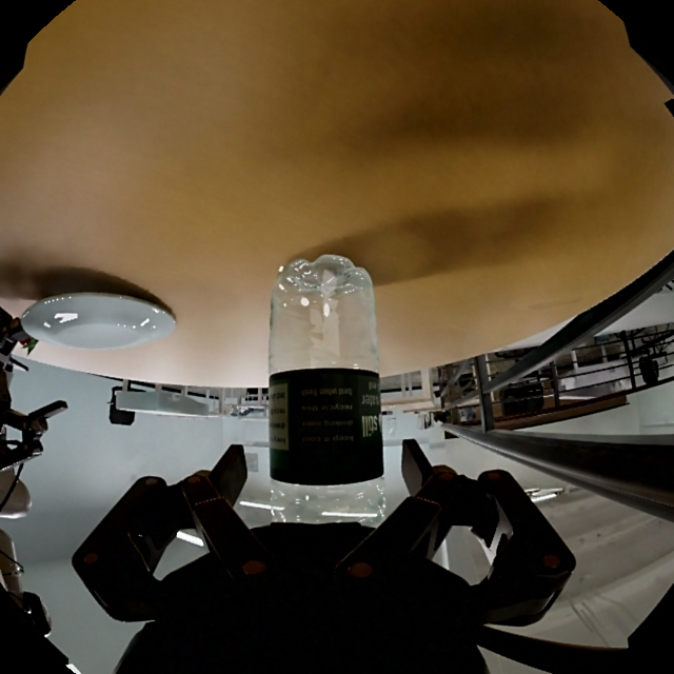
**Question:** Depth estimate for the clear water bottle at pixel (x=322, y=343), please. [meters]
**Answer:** 0.138 m

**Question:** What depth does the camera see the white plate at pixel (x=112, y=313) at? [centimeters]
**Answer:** 17.6 cm

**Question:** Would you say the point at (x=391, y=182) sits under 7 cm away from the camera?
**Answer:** No

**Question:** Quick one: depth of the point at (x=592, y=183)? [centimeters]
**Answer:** 8.8 cm

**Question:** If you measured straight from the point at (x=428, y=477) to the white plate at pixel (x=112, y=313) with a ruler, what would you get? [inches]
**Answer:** 9.1 in

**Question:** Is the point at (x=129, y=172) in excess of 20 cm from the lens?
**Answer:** No

